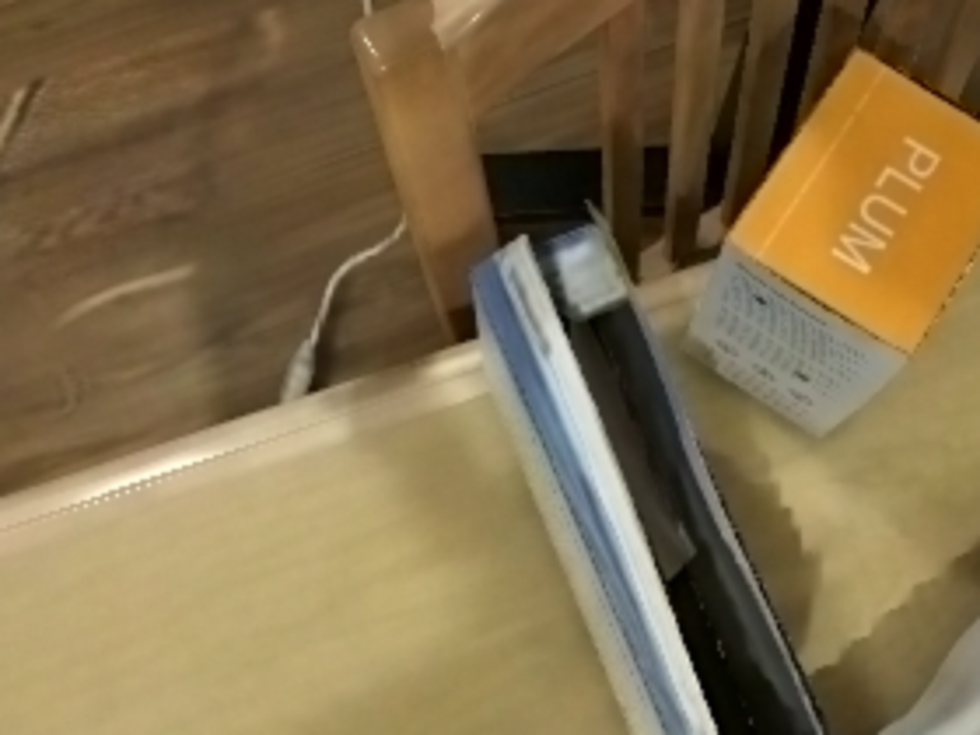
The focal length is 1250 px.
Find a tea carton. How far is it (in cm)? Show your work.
Position in the image: (932, 166)
Edges: (759, 187), (944, 306)
Apparent size = √((944 − 759)² + (306 − 187)²) = 220 px
True size ≈ 7.1 cm
Distance from the camera = focal length × true size / apparent size = 1250 × 7.1 / 220 = 40.3 cm
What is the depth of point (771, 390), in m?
0.51
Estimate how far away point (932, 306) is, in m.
0.40
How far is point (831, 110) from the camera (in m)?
0.42
